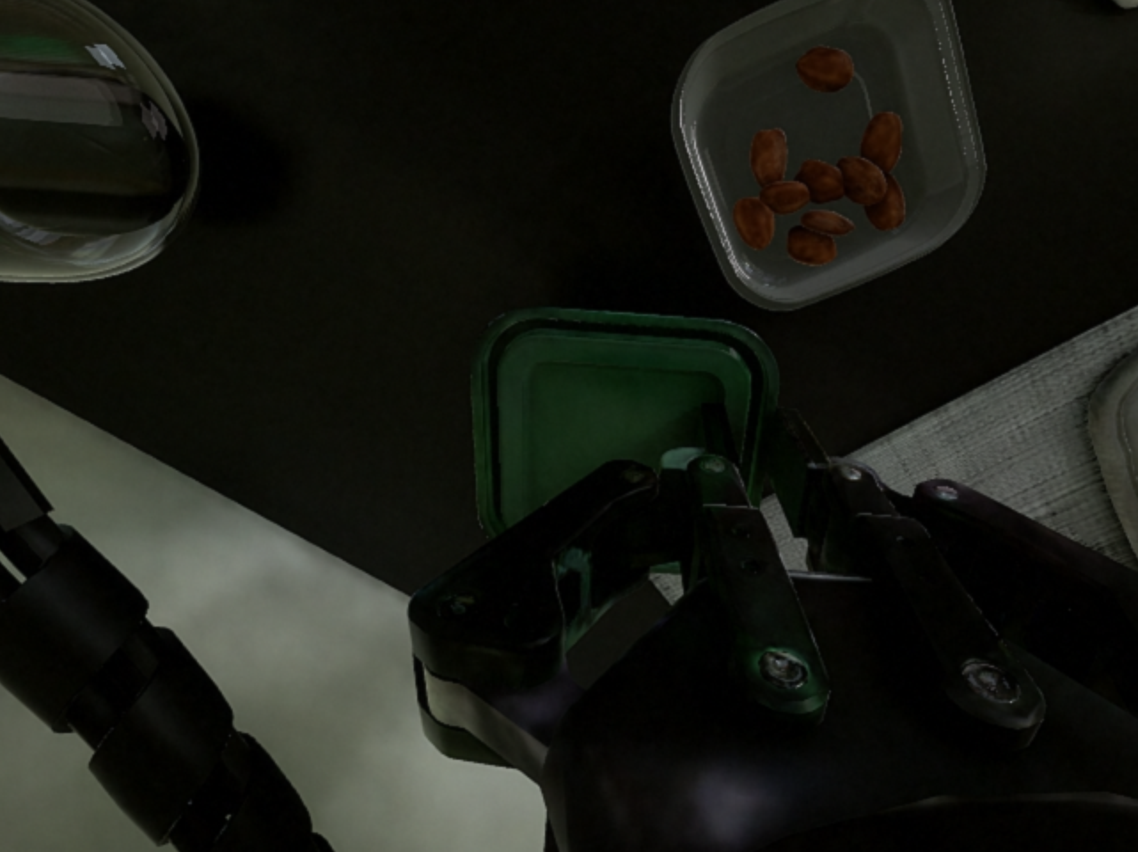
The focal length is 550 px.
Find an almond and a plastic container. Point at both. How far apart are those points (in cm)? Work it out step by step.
Almond: pixel (810, 251), depth: about 20.3 cm
Plastic container: pixel (732, 107), depth: about 19.6 cm
Difference across the image: about 5.8 cm
Depth difference = 20.3 - 19.6 = 0.7 cm
Total distance = sqrt(difference across the image^2 + depth difference^2) = sqrt(5.8^2 + 0.7^2) = 5.8 cm
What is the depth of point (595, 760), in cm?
6.3
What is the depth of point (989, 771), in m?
0.06
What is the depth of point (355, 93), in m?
0.20
